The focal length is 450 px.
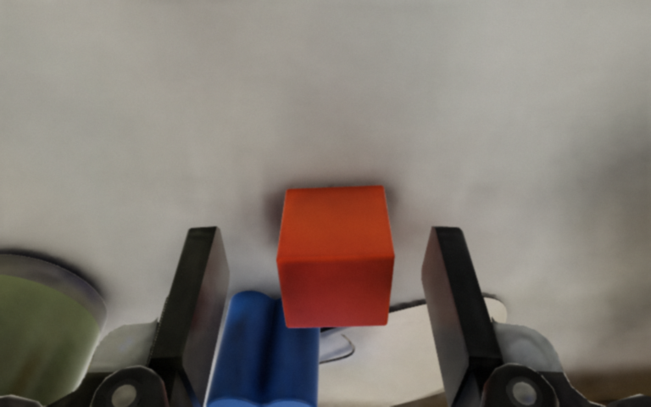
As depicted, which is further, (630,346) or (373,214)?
(630,346)

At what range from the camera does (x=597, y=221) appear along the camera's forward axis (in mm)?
141

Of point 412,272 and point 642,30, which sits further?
point 412,272

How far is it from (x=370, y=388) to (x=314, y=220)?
0.121 meters

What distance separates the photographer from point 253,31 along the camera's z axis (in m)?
0.102

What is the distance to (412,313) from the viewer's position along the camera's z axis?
171 millimetres

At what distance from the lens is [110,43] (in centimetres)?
10.4

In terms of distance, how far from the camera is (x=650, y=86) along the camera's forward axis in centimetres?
11.0

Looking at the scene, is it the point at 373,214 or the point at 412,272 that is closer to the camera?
the point at 373,214

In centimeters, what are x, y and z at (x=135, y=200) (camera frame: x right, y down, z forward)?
(-5.8, -0.1, 13.7)

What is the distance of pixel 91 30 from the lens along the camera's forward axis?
102 millimetres

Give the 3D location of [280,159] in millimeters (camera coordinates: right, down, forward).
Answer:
(-12, -12, 126)

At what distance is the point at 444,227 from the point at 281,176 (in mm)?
48

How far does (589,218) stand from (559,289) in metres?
0.036

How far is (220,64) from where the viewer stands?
0.352ft

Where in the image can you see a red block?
(336, 288)

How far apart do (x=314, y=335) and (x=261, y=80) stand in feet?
0.299

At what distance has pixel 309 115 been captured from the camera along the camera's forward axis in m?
0.116
